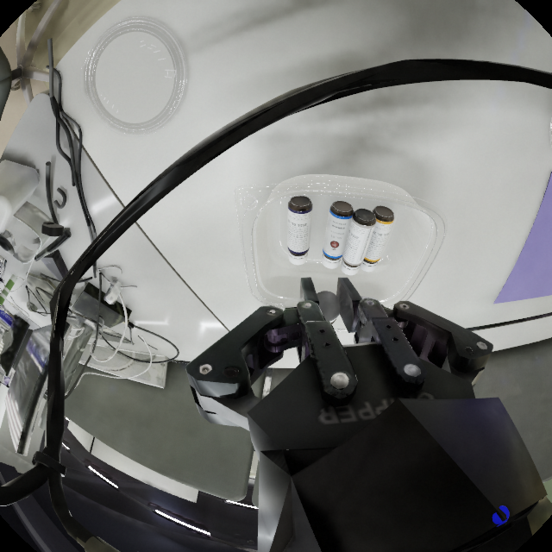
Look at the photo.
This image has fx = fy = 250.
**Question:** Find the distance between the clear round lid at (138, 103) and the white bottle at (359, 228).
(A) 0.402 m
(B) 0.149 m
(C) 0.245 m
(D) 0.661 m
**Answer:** (C)

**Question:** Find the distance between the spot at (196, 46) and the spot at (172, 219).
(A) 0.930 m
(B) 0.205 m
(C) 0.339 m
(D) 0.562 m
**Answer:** (B)

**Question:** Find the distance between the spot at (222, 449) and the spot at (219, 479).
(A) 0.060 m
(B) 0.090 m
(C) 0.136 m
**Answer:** (B)

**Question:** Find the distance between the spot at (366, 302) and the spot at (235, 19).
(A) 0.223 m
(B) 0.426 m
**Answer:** (A)

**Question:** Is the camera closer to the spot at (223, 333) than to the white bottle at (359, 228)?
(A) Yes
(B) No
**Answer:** (B)

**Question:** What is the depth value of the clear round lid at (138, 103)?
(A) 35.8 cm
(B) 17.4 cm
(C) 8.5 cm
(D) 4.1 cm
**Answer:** (B)

